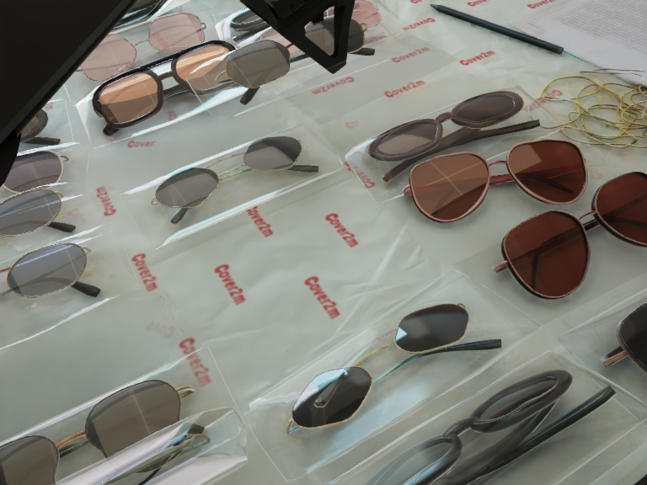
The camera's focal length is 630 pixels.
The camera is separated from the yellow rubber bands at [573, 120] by 0.55 m.
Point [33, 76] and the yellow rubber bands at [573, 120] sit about 0.47 m from each other.
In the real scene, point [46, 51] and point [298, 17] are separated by 0.27 m, point to point.
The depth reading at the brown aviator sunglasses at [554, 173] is 0.47 m.
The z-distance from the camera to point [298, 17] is 0.44 m.
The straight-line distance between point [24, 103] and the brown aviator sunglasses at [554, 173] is 0.39 m.
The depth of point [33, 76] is 0.19 m.
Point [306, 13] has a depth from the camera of 0.44 m.
